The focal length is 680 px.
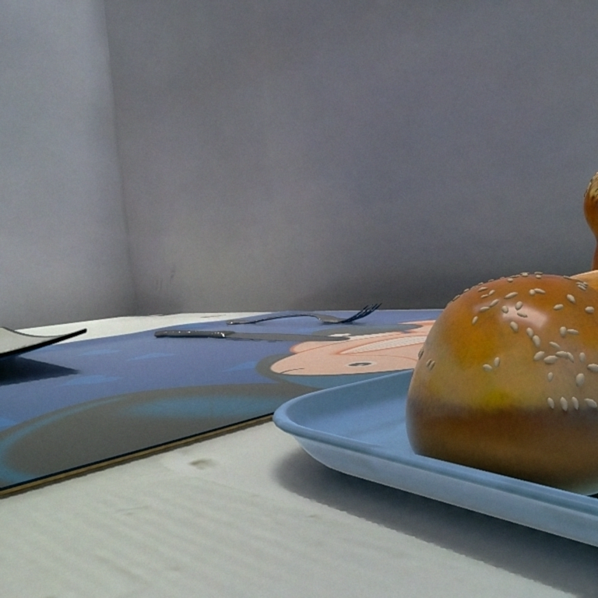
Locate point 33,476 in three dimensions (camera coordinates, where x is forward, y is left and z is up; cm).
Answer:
(19.4, 7.6, -5.1)

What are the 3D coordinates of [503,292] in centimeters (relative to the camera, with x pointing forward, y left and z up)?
(15.5, -4.7, 0.2)

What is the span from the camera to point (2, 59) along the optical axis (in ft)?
3.444

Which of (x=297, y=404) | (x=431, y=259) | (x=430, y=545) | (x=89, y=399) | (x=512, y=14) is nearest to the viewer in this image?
(x=430, y=545)

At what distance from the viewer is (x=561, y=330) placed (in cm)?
14.0

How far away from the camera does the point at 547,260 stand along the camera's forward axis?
0.648 m

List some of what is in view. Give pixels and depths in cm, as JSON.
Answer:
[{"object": "silver fork", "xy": [330, 318], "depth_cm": 62.5}, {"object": "white square plate", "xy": [14, 341], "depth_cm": 52.0}, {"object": "light blue tray", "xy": [373, 406], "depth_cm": 22.4}, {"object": "silver table knife", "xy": [322, 338], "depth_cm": 48.3}]

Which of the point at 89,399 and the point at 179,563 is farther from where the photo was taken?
the point at 89,399

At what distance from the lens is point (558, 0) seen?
605 mm

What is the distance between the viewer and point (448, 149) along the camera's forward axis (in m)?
0.708

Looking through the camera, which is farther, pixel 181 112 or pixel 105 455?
pixel 181 112

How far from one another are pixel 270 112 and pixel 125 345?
0.438m

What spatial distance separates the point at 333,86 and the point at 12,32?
57.5cm

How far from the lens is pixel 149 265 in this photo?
3.760ft

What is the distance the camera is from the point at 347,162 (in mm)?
807

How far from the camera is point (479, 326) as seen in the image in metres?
0.149

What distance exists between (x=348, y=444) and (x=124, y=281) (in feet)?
3.515

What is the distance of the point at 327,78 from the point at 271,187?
0.164 m
